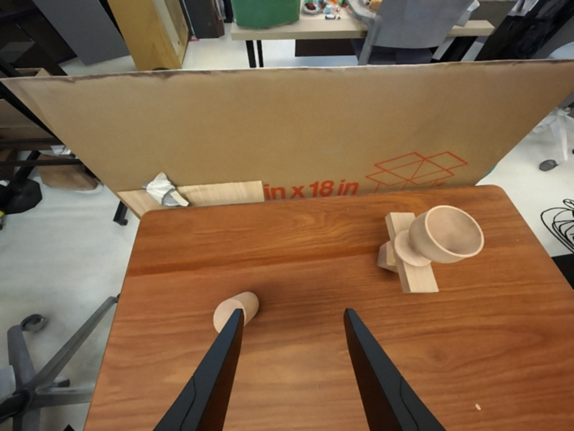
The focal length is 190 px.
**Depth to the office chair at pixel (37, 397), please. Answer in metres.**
0.635 m

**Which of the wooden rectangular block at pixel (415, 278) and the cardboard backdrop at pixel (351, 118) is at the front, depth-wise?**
the wooden rectangular block

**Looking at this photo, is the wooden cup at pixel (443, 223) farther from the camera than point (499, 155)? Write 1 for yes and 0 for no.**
0

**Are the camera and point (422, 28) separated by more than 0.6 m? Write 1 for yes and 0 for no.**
1

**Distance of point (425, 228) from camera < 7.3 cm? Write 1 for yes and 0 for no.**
0

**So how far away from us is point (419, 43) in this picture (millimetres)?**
921 mm

